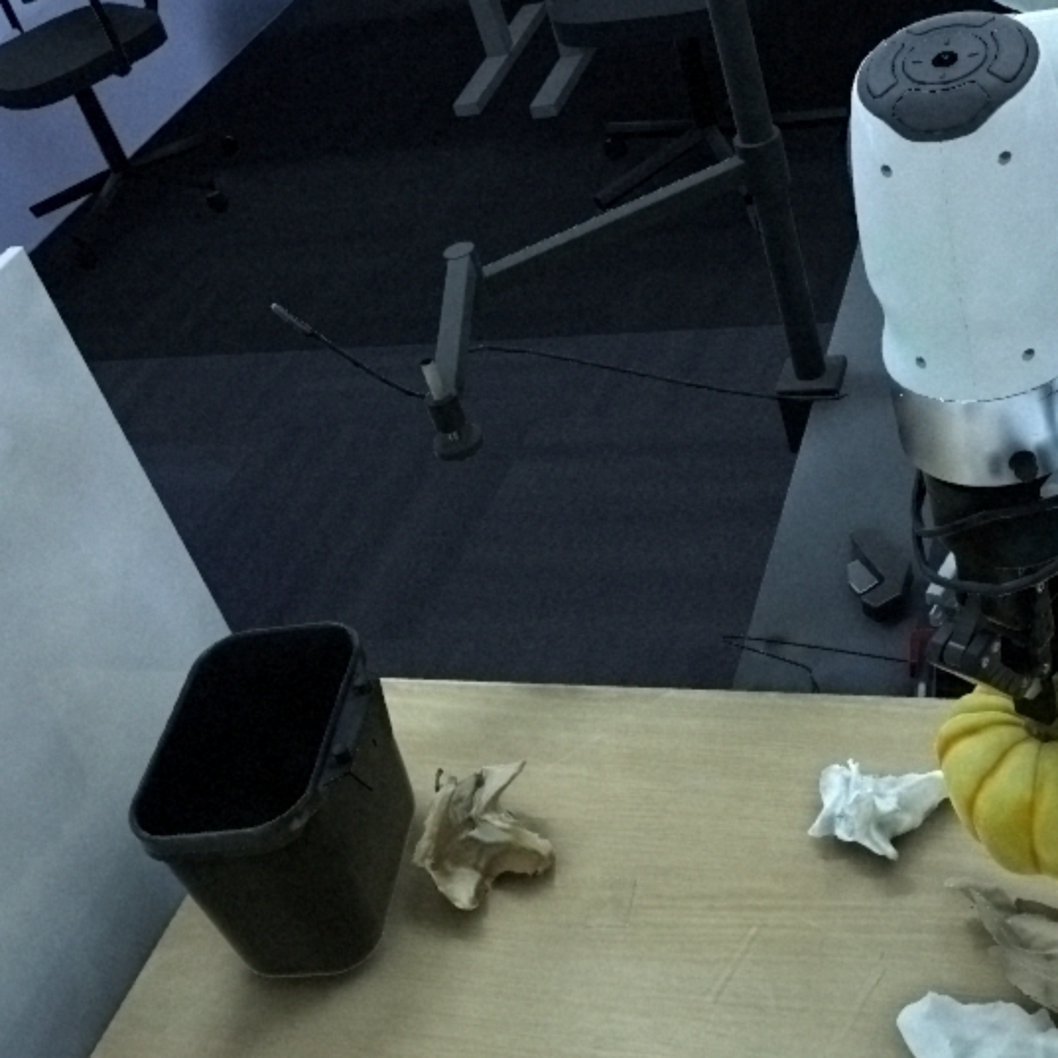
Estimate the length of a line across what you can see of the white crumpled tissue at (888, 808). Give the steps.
Actual size: about 7.0 cm
Opposite edges: (821, 794), (925, 817)
Size in the image = sqrt((925 - 821)^2 + (817 - 794)^2) = 107 px
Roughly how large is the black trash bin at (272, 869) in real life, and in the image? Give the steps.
Actual size: about 22.6 cm
Opposite edges: (234, 949), (325, 620)
Size in the image = sqrt((325 - 234)^2 + (949 - 620)^2) = 341 px
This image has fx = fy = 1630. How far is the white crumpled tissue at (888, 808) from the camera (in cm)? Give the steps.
Depth = focal length * actual size / size in the image = 1630 * 7.0 / 107 = 106.6 cm
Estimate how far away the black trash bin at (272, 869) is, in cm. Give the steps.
Depth = focal length * actual size / size in the image = 1630 * 22.6 / 341 = 108.0 cm
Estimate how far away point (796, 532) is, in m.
1.486
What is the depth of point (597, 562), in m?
2.729
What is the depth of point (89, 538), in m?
1.157
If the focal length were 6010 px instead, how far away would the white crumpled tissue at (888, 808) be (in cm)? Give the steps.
Depth = focal length * actual size / size in the image = 6010 * 7.0 / 107 = 393.2 cm
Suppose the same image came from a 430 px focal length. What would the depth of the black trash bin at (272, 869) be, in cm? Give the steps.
Depth = focal length * actual size / size in the image = 430 * 22.6 / 341 = 28.5 cm
